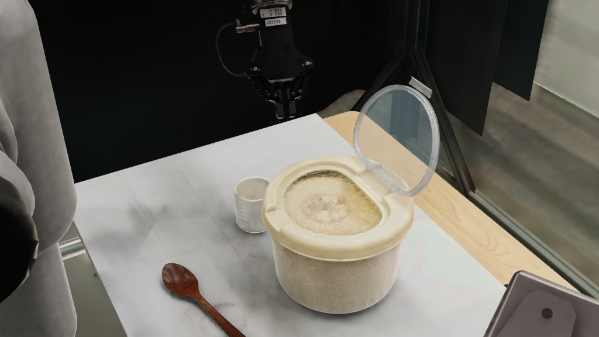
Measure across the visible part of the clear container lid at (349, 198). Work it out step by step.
True span ≈ 24.1 cm
Endpoints: (288, 249), (438, 126)
Span in pixels = √((438 - 288)² + (249 - 126)²) = 194 px
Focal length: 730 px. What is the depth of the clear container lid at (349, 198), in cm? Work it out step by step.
Depth = focal length · true span / span in pixels = 730 · 24.1 / 194 = 90.7 cm
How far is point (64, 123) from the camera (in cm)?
215.5
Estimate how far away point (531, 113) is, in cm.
261.7
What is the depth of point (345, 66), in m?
2.638
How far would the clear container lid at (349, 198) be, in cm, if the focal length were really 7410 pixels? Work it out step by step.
Depth = focal length · true span / span in pixels = 7410 · 24.1 / 194 = 920.5 cm
